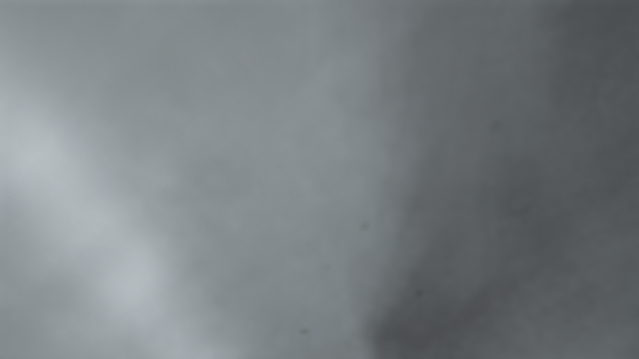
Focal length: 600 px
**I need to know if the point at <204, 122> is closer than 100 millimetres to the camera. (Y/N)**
Y

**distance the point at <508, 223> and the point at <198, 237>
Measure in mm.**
46 millimetres

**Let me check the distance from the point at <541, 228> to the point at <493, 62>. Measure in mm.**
28 millimetres

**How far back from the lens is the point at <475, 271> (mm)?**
92 millimetres

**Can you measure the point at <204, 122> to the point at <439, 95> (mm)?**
31 millimetres

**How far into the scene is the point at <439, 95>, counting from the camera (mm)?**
76 millimetres

